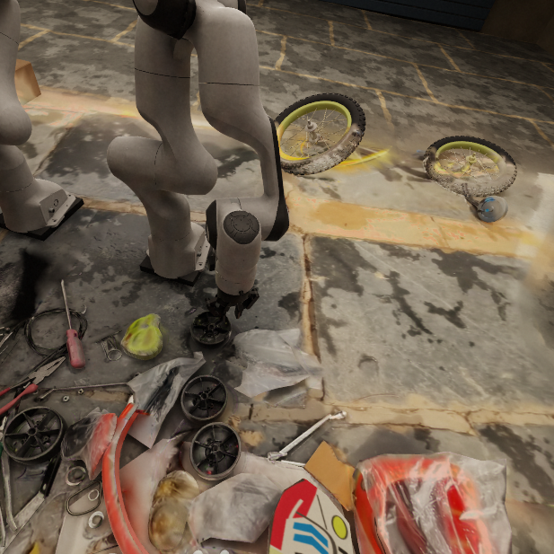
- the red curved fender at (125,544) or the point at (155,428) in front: The red curved fender at (125,544).
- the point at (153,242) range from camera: 96.0 cm.
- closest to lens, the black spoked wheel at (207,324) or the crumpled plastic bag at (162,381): The crumpled plastic bag.
